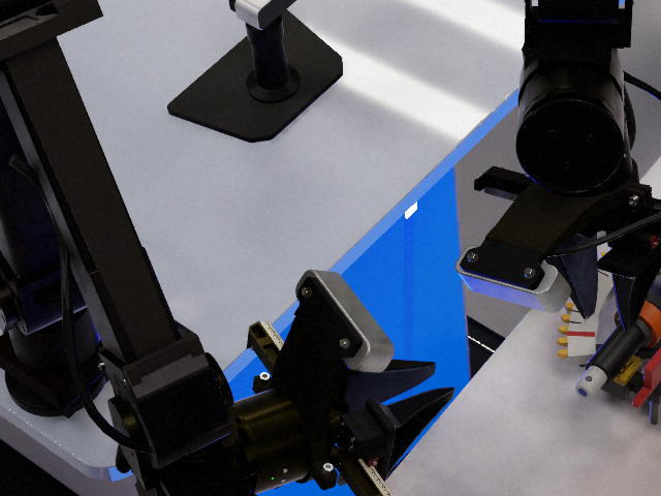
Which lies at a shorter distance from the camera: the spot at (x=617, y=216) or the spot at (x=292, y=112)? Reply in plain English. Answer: Looks like the spot at (x=617, y=216).
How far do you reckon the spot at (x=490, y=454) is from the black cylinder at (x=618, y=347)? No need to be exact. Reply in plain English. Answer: Looks like 12 cm.
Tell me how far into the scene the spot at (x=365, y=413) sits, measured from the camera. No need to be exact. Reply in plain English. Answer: Somewhere near 137 cm.
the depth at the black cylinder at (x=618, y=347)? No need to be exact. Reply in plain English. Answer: Approximately 148 cm.
